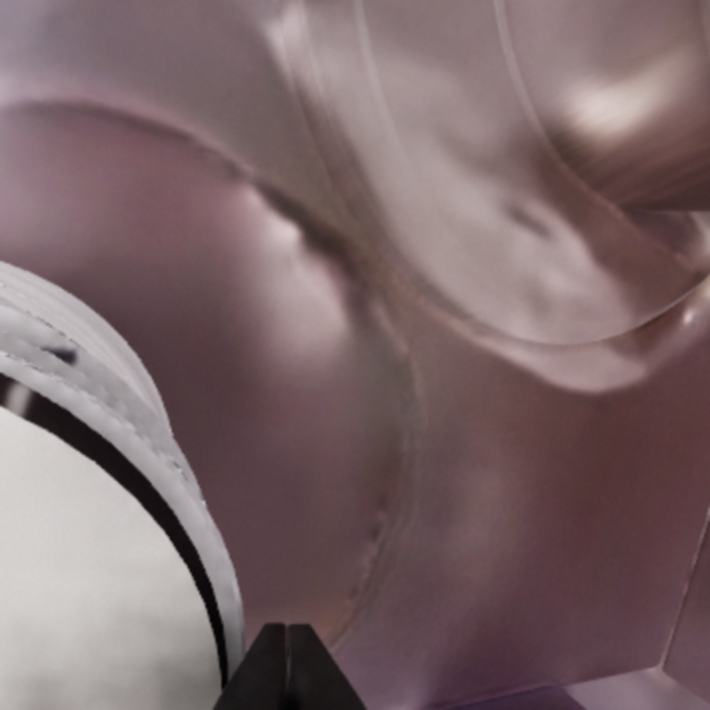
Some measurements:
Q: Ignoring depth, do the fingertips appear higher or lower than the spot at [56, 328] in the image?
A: lower
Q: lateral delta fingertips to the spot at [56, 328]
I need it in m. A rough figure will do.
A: 0.05 left
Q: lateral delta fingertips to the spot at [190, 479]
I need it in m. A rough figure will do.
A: 0.02 left
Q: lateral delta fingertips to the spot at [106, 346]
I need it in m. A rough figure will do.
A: 0.04 left
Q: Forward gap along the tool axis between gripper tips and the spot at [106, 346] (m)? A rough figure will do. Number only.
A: 0.05
